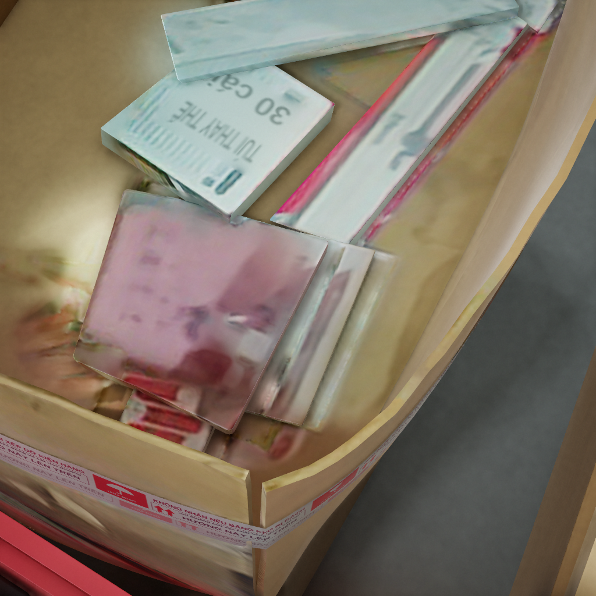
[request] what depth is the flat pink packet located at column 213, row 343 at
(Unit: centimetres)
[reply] 158 cm
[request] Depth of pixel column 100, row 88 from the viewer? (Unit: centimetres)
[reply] 170 cm
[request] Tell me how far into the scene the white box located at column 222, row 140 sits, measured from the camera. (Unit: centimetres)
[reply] 164 cm
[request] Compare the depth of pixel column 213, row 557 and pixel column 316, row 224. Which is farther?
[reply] pixel column 316, row 224
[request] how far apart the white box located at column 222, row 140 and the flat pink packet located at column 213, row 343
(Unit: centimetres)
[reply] 20 cm
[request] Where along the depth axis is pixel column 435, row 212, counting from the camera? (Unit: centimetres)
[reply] 167 cm
